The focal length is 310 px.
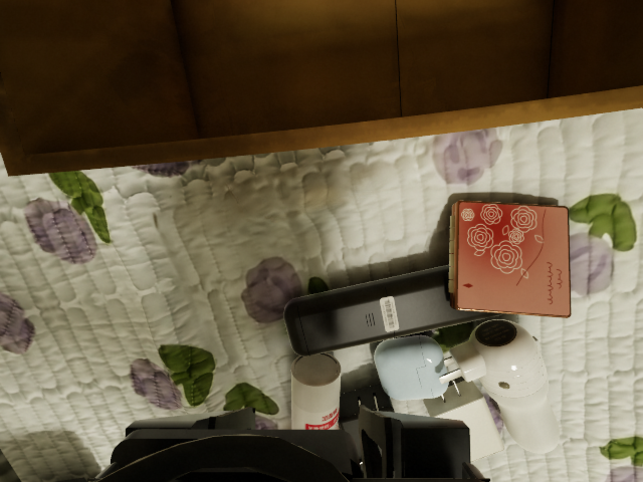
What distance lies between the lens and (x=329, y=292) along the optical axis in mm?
216

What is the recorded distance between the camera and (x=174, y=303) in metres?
0.212

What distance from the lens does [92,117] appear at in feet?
0.363

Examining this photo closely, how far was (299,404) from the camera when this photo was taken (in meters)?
0.219

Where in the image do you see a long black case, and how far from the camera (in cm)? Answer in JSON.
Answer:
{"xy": [393, 298], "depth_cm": 20.6}

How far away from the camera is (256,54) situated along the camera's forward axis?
0.581 ft

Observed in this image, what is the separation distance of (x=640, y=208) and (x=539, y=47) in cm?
12.3

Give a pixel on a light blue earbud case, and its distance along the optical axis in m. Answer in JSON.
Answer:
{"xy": [414, 365], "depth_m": 0.227}

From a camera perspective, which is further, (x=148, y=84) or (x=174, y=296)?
(x=174, y=296)

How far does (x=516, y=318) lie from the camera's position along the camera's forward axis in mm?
236

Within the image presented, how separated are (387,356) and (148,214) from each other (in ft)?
0.623

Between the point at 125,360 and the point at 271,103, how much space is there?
205 millimetres

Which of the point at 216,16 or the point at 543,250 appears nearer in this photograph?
the point at 216,16

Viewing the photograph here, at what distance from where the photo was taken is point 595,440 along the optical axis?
25.2 centimetres

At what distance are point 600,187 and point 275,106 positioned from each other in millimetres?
209

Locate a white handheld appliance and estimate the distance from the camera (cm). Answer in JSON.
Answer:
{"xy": [525, 386], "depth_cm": 20.4}

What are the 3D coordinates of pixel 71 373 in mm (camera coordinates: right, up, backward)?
(-183, -97, -229)

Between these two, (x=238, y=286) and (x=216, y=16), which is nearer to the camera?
(x=216, y=16)

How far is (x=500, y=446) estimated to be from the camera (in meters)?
0.245

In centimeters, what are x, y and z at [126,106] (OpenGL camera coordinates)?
(-8.0, 5.5, -12.8)
